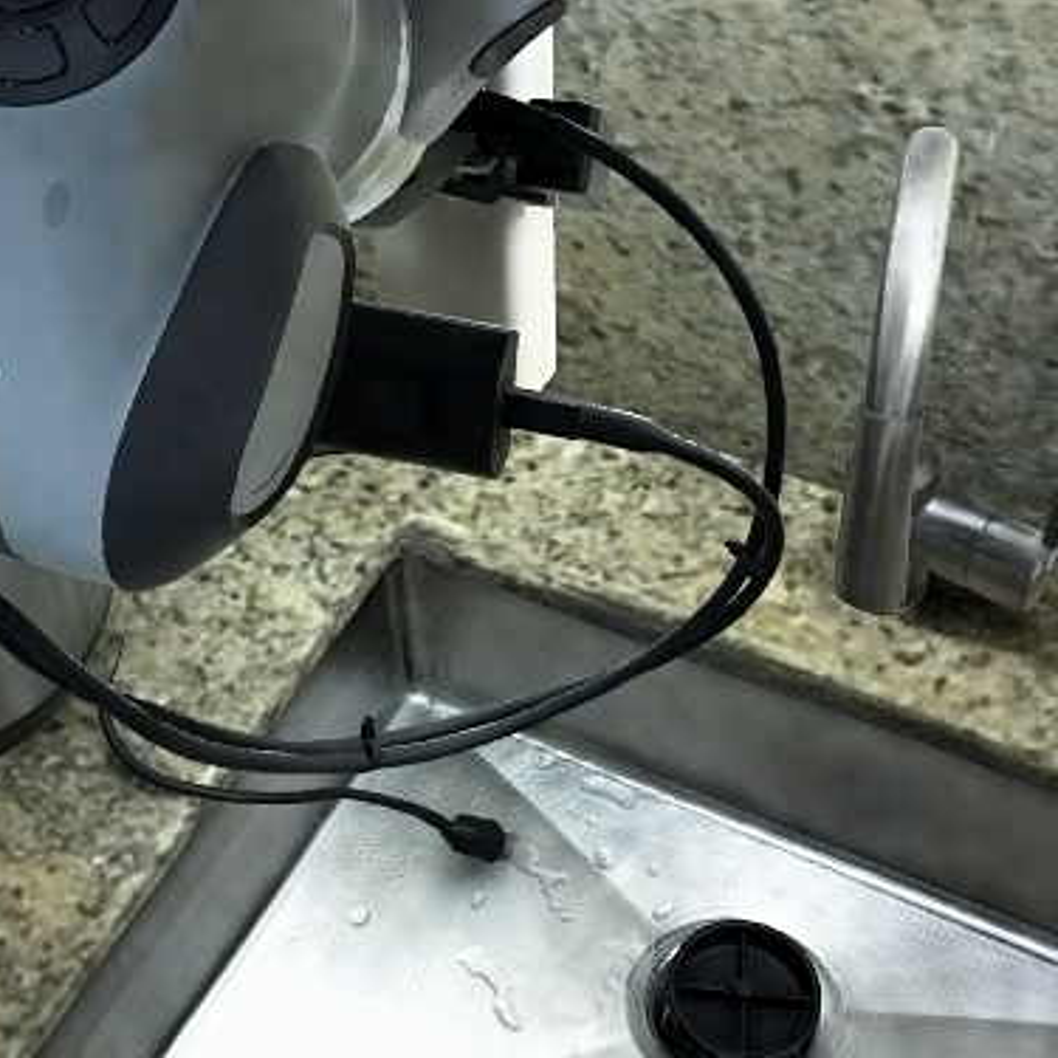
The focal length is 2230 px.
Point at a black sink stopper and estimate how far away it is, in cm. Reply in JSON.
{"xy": [746, 977], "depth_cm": 120.8}
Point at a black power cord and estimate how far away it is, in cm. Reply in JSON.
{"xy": [492, 836], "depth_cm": 127.4}
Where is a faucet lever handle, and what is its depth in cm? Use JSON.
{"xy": [1017, 574], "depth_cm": 111.3}
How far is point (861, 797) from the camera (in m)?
1.224
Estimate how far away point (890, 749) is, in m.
1.183
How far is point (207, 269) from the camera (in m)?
0.490
